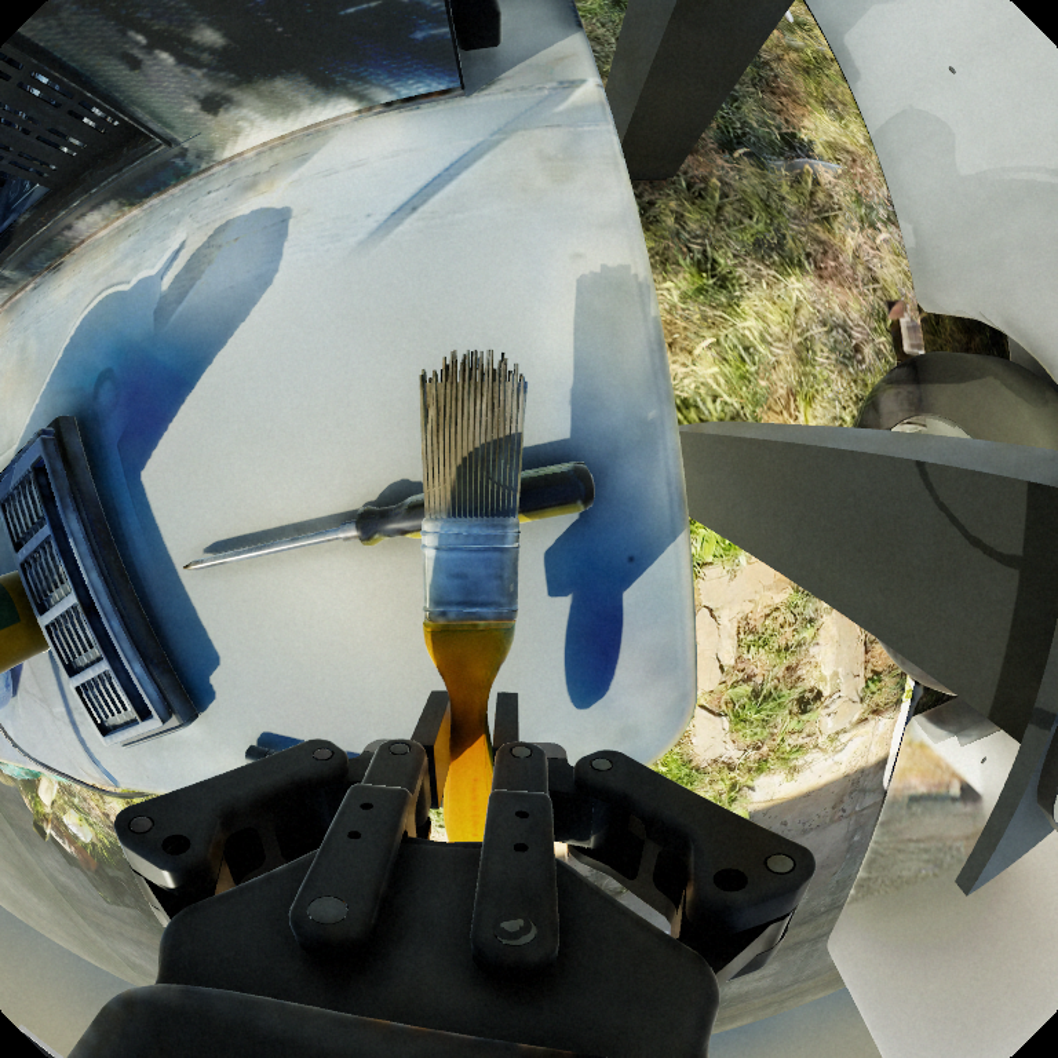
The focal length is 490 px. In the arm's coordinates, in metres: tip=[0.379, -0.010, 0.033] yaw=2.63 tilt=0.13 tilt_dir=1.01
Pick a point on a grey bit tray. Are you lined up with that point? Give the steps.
Grey bit tray: at (124, 708)
Where the gripper would land: (485, 655)
Gap right in the picture ≈ -0.181 m
Gap up in the picture ≈ -0.035 m
Picture right, in the arm's axes = (cos(yaw), sin(yaw)) = (cos(2.63), sin(2.63)) = (-0.872, 0.490)
Picture up, in the arm's axes = (-sin(yaw), cos(yaw)) = (-0.490, -0.872)
Move = gap right * picture right + gap up * picture up = -0.181 * (-0.872, 0.490) + (-0.035) * (-0.490, -0.872) = (0.175, -0.058) m
Target = tip + move = (0.379, -0.010) + (0.175, -0.058) = (0.554, -0.068) m
Length of the move = sqrt(0.175^2 + (-0.058)^2) = 0.184 m
Lined up (within 0.02 m)? 0.184 >= 0.02, so no
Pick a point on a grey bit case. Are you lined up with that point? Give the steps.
Grey bit case: at (185, 719)
Where the gripper would land: (485, 655)
Gap right in the picture ≈ -0.149 m
Gap up in the picture ≈ -0.043 m
Picture right, in the arm's axes = (cos(yaw), sin(yaw)) = (cos(2.63), sin(2.63)) = (-0.872, 0.490)
Picture up, in the arm's axes = (-sin(yaw), cos(yaw)) = (-0.490, -0.872)
Move = gap right * picture right + gap up * picture up = -0.149 * (-0.872, 0.490) + (-0.043) * (-0.490, -0.872) = (0.151, -0.036) m
Target = tip + move = (0.379, -0.010) + (0.151, -0.036) = (0.530, -0.046) m
Length of the move = sqrt(0.151^2 + (-0.036)^2) = 0.155 m
Lined up (within 0.02 m)? 0.155 >= 0.02, so no
